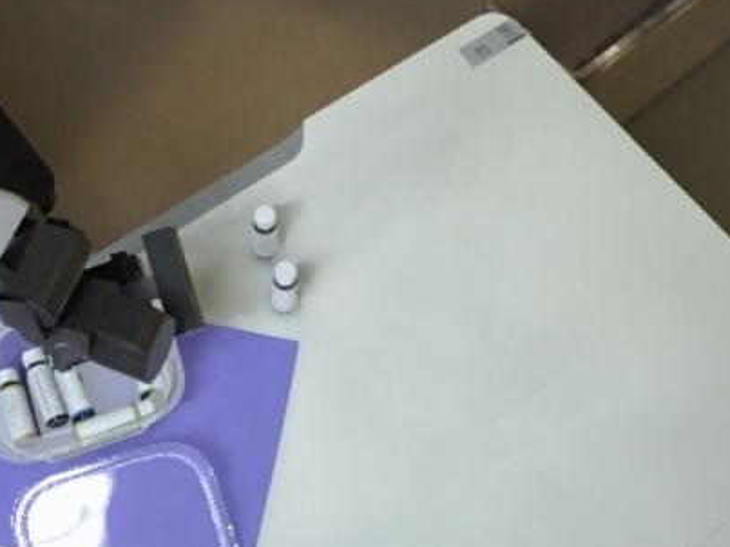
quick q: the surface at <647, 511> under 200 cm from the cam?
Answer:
Yes.
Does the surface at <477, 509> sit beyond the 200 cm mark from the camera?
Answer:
No.
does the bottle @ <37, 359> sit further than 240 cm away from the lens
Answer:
No.
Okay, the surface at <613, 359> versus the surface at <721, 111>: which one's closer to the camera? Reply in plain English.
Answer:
It looks like the surface at <613, 359> is nearer.
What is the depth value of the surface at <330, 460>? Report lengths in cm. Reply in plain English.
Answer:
Close to 113.2 cm.
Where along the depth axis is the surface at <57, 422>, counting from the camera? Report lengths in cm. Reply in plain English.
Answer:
The depth is 111.3 cm.
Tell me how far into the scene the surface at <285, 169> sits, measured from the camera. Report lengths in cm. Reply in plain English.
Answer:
It's roughly 127.3 cm from the lens.
